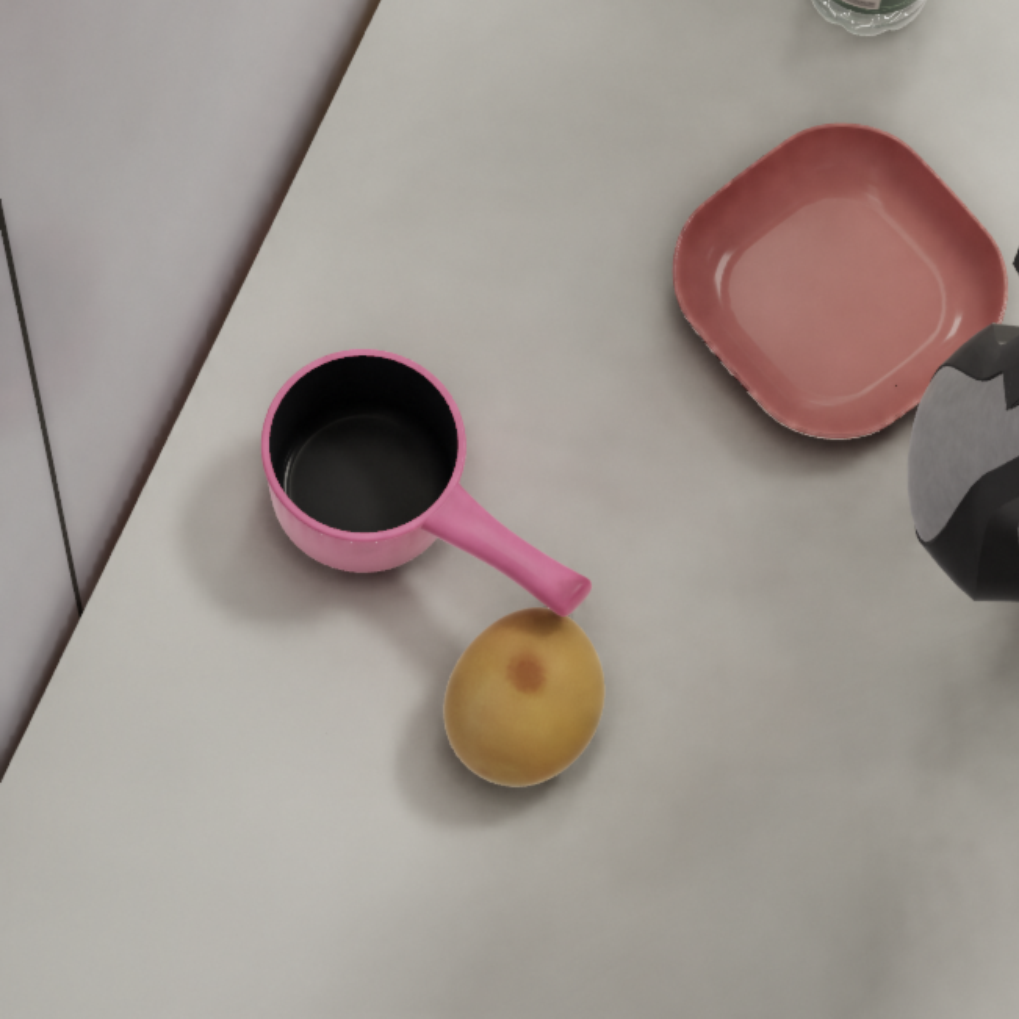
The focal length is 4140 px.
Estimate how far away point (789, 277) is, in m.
1.83
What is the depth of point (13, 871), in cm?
172.6
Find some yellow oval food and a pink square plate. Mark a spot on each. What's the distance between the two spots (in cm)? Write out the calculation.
Yellow oval food: pixel (504, 680), depth: about 171.0 cm
Pink square plate: pixel (830, 320), depth: about 182.9 cm
Gap in the image plane: about 20.7 cm
Depth gap = 182.9 - 171.0 = 11.9 cm
Straight-line distance = sqrt(gap in the image plane^2 + depth gap^2) = sqrt(20.7^2 + 11.9^2) = 23.9 cm
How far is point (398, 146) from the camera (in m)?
1.85
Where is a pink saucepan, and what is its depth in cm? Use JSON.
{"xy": [376, 426], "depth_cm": 180.1}
